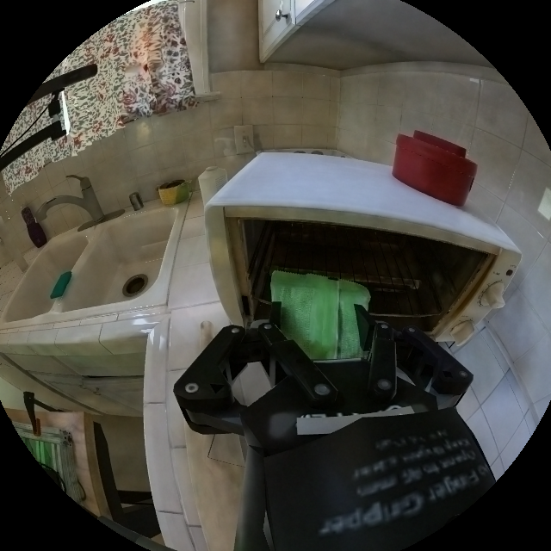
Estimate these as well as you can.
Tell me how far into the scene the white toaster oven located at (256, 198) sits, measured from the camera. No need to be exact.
16 cm

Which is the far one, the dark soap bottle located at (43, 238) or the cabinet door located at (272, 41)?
the dark soap bottle

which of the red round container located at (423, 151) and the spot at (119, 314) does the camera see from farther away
the spot at (119, 314)

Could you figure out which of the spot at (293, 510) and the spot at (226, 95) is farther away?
the spot at (226, 95)

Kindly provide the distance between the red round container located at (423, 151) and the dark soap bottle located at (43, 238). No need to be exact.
137 cm

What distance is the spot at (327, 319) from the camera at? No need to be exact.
15 cm

